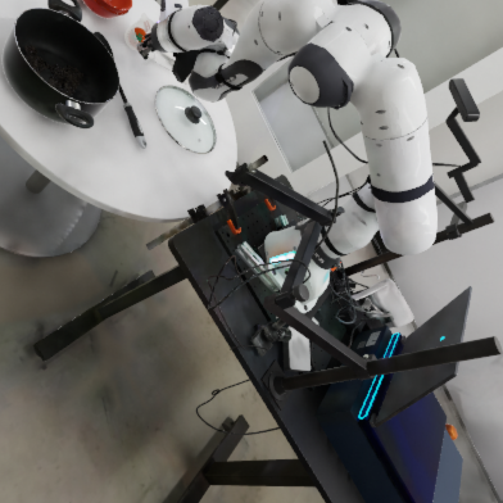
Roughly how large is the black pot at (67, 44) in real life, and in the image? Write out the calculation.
Actual size ≈ 28.7 cm
Edge pixels: (24, 11), (93, 122)
Size in the image = √((93 − 24)² + (122 − 11)²) = 131 px
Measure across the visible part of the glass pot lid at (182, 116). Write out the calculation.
Actual size ≈ 24.7 cm
Edge pixels: (157, 91), (214, 148)
Size in the image = √((214 − 157)² + (148 − 91)²) = 81 px
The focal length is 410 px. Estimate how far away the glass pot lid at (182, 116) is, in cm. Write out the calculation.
Distance = focal length × actual size ÷ size in the image = 410 × 24.7 ÷ 81 = 125.0 cm
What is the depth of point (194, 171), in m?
1.255
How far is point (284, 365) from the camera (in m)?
0.950
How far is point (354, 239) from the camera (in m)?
0.894
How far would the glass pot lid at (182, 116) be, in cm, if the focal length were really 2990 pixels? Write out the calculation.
Distance = focal length × actual size ÷ size in the image = 2990 × 24.7 ÷ 81 = 911.8 cm
